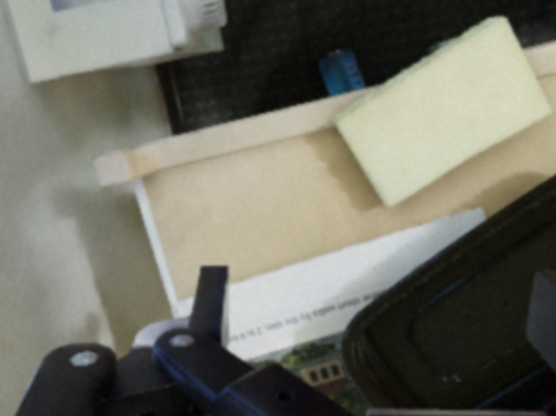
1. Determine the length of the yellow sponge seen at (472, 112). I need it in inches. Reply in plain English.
Around 5 inches long.
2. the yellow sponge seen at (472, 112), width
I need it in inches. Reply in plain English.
My estimate is 3 inches.
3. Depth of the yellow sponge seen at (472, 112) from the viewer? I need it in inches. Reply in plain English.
About 13 inches from the camera.
